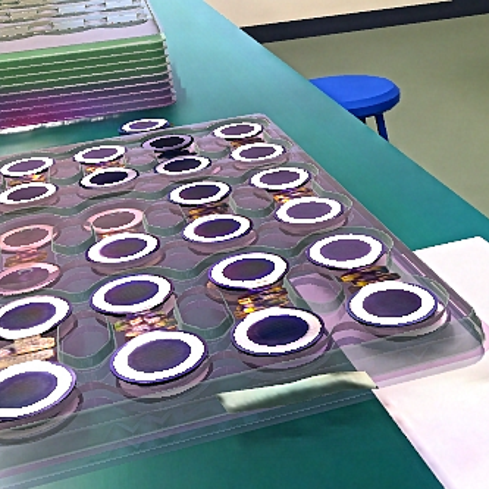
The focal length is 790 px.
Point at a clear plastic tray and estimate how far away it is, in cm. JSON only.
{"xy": [127, 428], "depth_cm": 31.9}
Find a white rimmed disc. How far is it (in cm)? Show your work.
Position in the image: (157, 351)
Edges: (110, 364), (206, 342)
Apparent size = sqrt((206 - 110)^2 + (364 - 342)^2) = 98 px
Real size ≈ 4.3 cm
Distance from the camera = focal length * real size / apparent size = 790 * 4.3 / 98 = 34.7 cm
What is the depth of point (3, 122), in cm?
80.7
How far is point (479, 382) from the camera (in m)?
0.347
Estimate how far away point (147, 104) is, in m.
0.834
